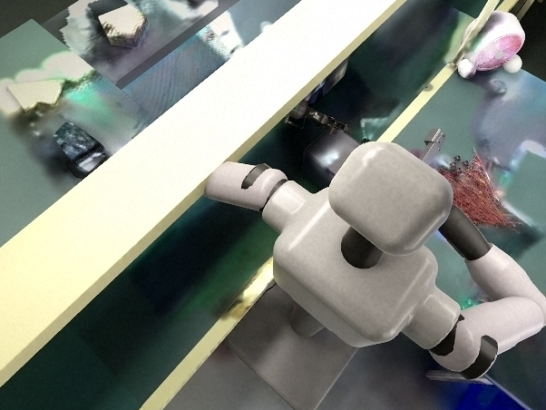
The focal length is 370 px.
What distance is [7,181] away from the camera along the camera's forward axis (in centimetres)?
126.4

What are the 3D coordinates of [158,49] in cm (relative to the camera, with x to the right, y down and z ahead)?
(-49.3, -66.7, 157.3)

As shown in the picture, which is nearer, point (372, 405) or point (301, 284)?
point (301, 284)

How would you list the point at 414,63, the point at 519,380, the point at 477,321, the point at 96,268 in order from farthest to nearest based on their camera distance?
the point at 414,63
the point at 519,380
the point at 96,268
the point at 477,321

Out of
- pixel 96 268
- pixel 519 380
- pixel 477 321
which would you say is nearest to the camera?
pixel 477 321

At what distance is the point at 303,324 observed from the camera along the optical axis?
119.3 centimetres

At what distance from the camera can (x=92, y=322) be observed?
1081 mm

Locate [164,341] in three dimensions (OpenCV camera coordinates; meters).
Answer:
(-0.316, 0.398, 1.061)

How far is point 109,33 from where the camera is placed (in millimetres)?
1533

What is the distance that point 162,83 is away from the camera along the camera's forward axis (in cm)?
144.6

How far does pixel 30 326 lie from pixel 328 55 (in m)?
0.85

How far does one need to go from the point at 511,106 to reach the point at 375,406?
1383 millimetres

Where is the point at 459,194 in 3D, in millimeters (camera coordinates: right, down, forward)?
(641, -36, 1261)

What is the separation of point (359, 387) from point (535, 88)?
1.47m

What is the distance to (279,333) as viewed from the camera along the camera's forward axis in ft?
5.00

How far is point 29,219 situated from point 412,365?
1.70 m

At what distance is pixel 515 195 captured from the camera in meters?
1.26

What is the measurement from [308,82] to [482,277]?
586 mm

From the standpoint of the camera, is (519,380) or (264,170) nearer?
(264,170)

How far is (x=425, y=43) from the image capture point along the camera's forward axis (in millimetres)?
1553

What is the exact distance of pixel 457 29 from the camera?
5.206 feet

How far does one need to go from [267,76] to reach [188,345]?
771mm

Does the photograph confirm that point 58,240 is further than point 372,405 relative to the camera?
No
